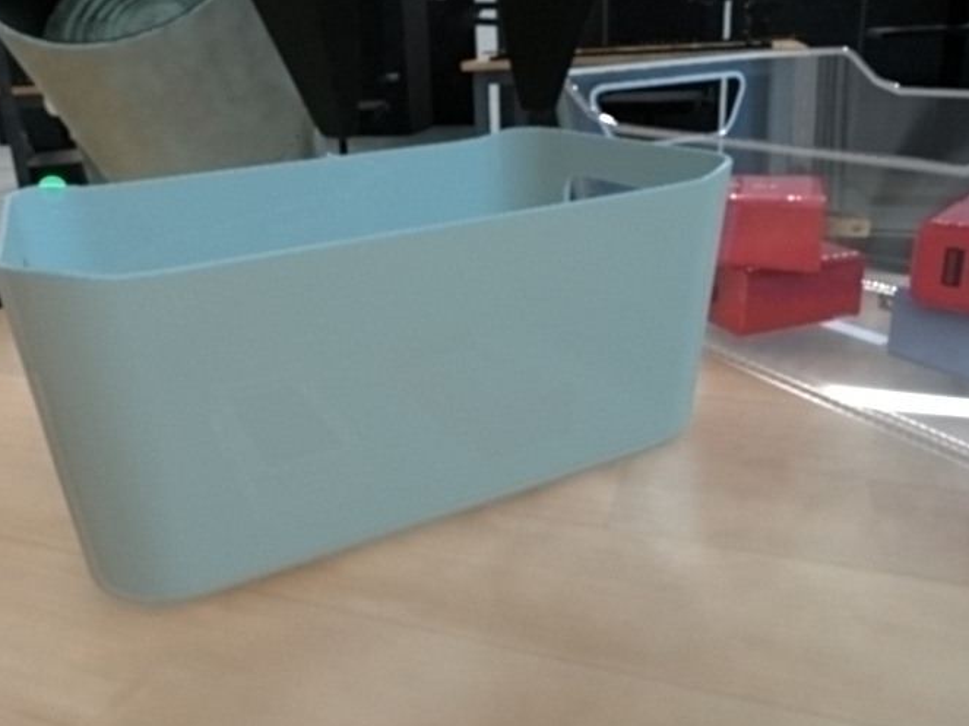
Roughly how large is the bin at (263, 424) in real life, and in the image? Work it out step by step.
Real size ≈ 17.5 cm
Edge pixels: (35, 403), (705, 322)
Size in pixels = √((705 − 35)² + (403 − 322)²) = 675 px
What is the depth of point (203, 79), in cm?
29.5
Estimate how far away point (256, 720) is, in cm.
15.8
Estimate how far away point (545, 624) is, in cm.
17.9
